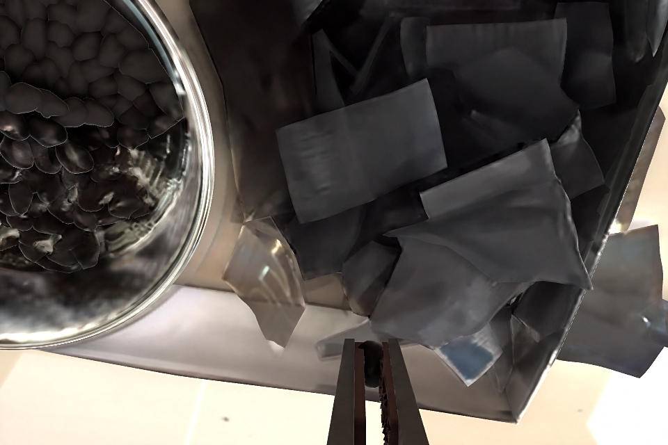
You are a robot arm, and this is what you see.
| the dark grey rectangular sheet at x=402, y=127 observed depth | 25 centimeters |
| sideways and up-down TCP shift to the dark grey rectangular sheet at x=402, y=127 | right: 1 centimeter, up: 8 centimeters |
